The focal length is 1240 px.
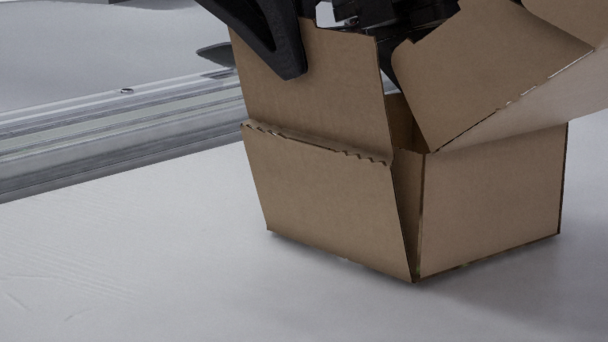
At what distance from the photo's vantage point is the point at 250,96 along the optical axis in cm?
59.5

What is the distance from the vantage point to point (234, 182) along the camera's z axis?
28.32 inches

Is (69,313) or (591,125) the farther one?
(591,125)

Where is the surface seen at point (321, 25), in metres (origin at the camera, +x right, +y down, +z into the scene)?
(0.016, -0.139, 1.183)

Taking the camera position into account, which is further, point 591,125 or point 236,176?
point 591,125

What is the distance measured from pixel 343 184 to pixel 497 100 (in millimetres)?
86

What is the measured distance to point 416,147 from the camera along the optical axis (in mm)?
690

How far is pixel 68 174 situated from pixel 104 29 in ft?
1.311

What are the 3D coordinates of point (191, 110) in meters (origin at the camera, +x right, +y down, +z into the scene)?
(-0.078, -0.042, 0.852)

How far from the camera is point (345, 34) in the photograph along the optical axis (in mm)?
525

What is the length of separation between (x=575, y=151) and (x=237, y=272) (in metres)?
0.317

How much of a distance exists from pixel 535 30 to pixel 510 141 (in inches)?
4.36

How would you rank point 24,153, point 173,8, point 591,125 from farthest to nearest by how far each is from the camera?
point 173,8 → point 591,125 → point 24,153

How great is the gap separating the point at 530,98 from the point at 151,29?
0.666m

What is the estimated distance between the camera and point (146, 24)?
3.803 ft

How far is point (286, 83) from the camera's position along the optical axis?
0.570m

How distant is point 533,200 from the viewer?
61.3cm

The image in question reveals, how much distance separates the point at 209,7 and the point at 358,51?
0.255 ft

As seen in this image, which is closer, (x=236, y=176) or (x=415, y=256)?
(x=415, y=256)

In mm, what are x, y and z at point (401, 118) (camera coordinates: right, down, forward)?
(54, -29, 684)

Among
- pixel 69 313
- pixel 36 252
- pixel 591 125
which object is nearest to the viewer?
pixel 69 313

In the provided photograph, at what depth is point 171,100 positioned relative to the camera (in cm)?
87.5

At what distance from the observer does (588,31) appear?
1.539 feet
